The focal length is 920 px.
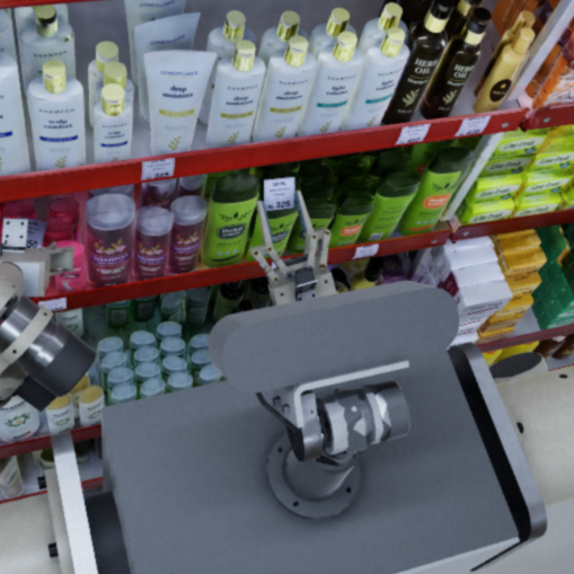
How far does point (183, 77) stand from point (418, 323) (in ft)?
1.75

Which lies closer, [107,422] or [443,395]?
[107,422]

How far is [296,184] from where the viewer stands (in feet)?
4.34

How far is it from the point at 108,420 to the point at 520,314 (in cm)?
118.6

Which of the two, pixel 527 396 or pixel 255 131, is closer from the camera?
pixel 527 396

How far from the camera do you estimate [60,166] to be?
42.10 inches

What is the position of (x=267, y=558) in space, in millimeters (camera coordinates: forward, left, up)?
(663, 14, -194)

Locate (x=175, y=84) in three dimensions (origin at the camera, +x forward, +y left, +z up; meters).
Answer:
(1.010, 0.123, 0.224)

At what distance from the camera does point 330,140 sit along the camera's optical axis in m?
1.17

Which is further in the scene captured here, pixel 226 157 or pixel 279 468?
pixel 226 157

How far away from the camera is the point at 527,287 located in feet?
5.42

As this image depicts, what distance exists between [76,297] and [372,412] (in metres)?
0.86

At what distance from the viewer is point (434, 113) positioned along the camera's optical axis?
3.972ft

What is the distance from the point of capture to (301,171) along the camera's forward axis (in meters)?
1.37

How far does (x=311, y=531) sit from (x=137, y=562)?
0.415 ft

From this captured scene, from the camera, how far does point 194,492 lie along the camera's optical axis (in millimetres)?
676

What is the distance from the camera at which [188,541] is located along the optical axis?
2.164 feet
